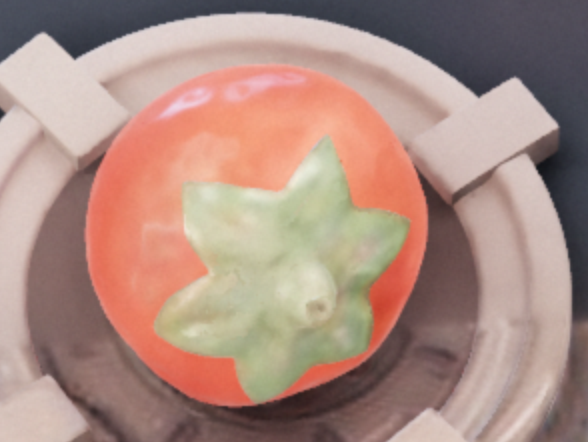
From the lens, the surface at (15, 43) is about 23.3 in away.
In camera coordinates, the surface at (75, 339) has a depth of 22.3 in.
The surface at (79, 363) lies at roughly 22.3 in from the camera.
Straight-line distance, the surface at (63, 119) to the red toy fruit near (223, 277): 2.1 in.
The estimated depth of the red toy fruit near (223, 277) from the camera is 20.9 in.
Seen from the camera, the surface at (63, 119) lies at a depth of 22.7 in.
